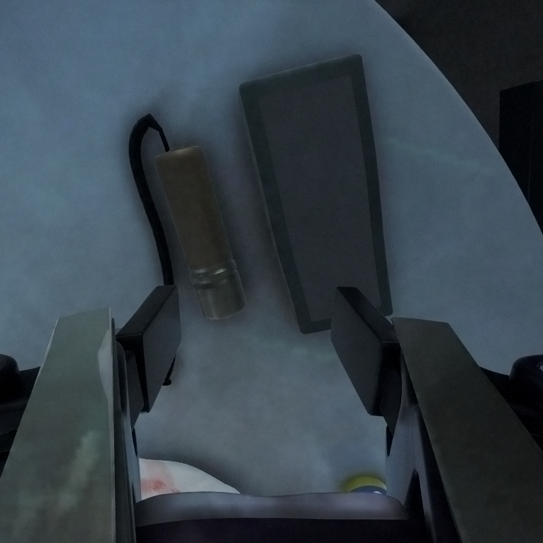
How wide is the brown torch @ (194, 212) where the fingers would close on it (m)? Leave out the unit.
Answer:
0.024
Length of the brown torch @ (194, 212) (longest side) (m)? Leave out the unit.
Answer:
0.088
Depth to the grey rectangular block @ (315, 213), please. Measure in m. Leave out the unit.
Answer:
0.143
